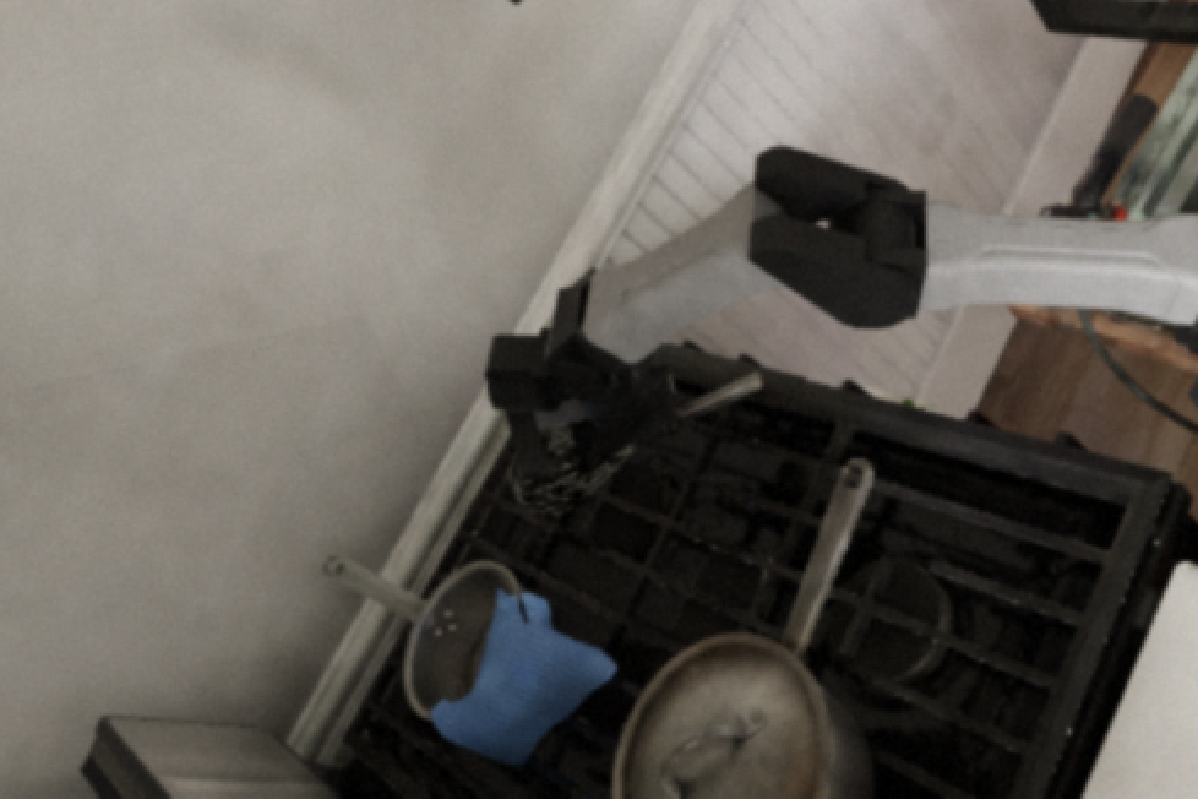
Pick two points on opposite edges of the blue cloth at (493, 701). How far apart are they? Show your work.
Real span ≈ 13.3 cm
Edge pixels: (456, 744), (555, 631)
Span in pixels = √((555 - 456)² + (744 - 631)²) = 150 px
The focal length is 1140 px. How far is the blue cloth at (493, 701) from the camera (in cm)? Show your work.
Distance = focal length × real span / span in pixels = 1140 × 13.3 / 150 = 101.1 cm
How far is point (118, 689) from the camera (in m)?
1.179
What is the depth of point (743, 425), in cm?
118.5
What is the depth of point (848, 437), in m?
1.055
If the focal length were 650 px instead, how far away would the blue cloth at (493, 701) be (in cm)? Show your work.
Distance = focal length × real span / span in pixels = 650 × 13.3 / 150 = 57.6 cm
